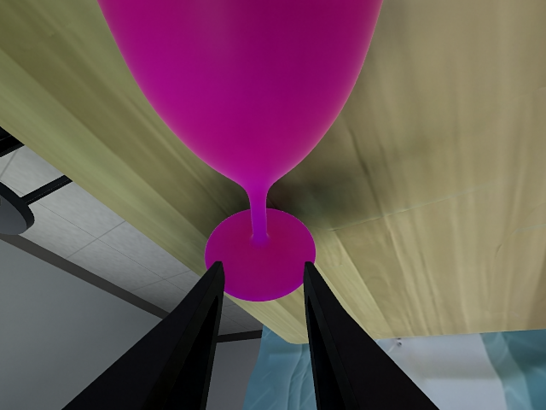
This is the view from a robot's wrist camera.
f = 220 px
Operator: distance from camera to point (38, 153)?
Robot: about 17.3 cm
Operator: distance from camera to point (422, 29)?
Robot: about 9.9 cm
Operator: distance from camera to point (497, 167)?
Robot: about 13.7 cm
